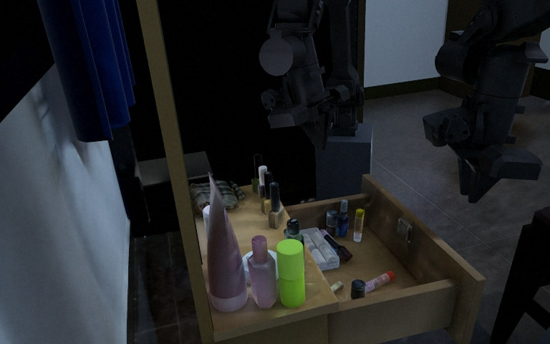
Which of the surface at 329,178 and the pink lotion tube located at 230,261 is at the greater distance from the camera?
The surface at 329,178
Determine the distance from the pink lotion tube located at 230,261 to the lime green bottle located at 295,294.
0.101 m
Out of the lime green bottle located at 295,294 and the surface at 505,305, which is closer in?
The lime green bottle located at 295,294
